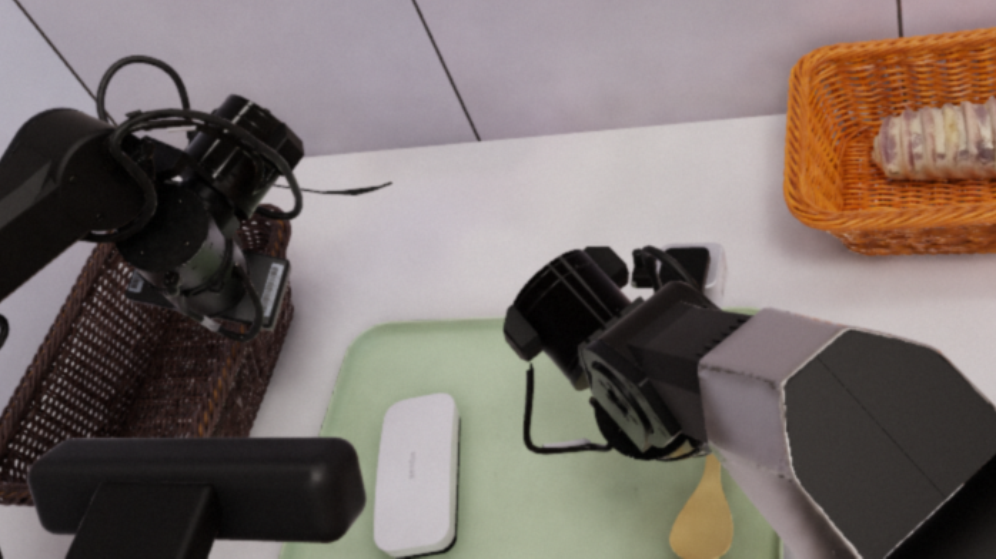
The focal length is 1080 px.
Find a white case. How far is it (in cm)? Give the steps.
Location: (408, 474)
Edges: (376, 474), (459, 477)
Size in pixels = √((459 - 376)² + (477 - 474)²) = 83 px
Actual size ≈ 6.3 cm
Distance from the camera = focal length × actual size / size in pixels = 1080 × 6.3 / 83 = 82.0 cm
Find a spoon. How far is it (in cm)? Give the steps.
Location: (704, 522)
Edges: (687, 501), (731, 522)
Size in pixels = √((731 - 687)² + (522 - 501)²) = 49 px
Actual size ≈ 3.4 cm
Distance from the camera = focal length × actual size / size in pixels = 1080 × 3.4 / 49 = 74.9 cm
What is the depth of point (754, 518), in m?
0.74
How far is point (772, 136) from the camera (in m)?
0.98
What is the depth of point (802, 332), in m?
0.39
